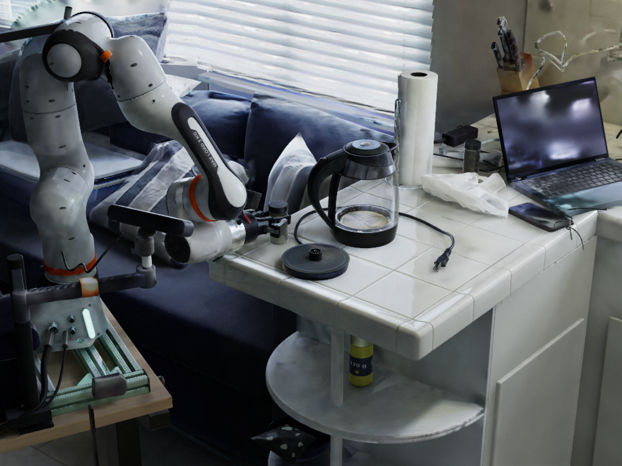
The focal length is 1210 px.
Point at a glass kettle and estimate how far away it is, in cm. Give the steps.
Pixel: (360, 169)
Opposite edges: (353, 141), (353, 247)
Size in pixels = 247 - 141 = 106 px
Physical size ≈ 24.1 cm
Depth = focal length · physical size / size in pixels = 1210 · 24.1 / 106 = 275.1 cm
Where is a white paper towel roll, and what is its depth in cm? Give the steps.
Pixel: (418, 104)
Opposite edges: (410, 184), (417, 69)
Size in pixels = √((417 - 410)² + (184 - 69)²) = 115 px
Physical size ≈ 29.1 cm
Depth = focal length · physical size / size in pixels = 1210 · 29.1 / 115 = 306.2 cm
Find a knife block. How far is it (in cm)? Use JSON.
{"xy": [520, 63], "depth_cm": 344.2}
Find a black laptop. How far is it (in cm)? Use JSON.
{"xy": [544, 169], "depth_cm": 312.4}
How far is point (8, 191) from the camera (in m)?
4.14
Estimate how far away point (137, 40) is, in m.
2.40
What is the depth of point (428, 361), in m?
2.81
